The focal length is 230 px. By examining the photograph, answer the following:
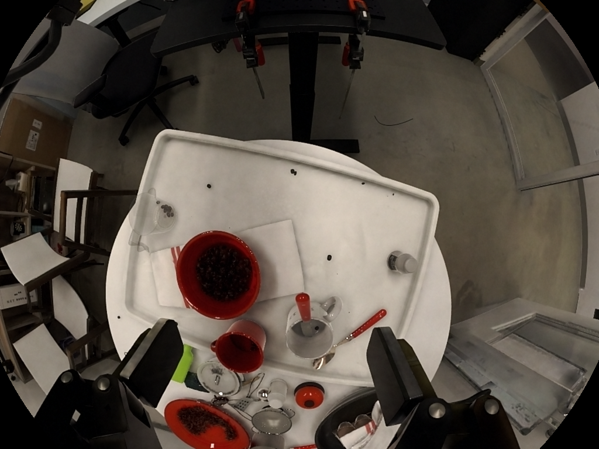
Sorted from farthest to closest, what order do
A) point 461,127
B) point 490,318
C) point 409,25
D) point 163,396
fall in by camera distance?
point 461,127 > point 490,318 > point 163,396 > point 409,25

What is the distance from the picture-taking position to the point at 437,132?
3.902 ft

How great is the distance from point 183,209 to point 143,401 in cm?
44.0

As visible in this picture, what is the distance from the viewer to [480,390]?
0.60 m

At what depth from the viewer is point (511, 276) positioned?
115.6cm

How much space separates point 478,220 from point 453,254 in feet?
1.05

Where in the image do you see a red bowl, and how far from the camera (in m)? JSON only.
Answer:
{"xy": [203, 301], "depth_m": 0.397}

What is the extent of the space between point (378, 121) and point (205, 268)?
4.028 feet

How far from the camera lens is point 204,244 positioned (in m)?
0.40

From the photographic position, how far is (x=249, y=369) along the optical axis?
355 millimetres

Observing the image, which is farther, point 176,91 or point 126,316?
point 176,91

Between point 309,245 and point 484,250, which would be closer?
point 309,245

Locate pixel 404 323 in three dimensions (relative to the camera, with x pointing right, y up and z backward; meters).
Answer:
(0.221, -0.208, -0.411)

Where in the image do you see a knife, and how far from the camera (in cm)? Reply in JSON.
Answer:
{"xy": [303, 306], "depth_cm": 27.2}

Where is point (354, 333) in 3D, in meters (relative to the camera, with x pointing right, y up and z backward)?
(0.113, -0.224, -0.419)

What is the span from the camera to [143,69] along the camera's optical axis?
2.460 feet

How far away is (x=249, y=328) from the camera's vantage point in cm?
38.7

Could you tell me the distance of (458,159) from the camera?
46.59 inches

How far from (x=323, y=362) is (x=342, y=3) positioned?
720 millimetres

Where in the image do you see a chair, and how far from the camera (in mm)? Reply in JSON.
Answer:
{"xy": [79, 321], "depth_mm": 762}
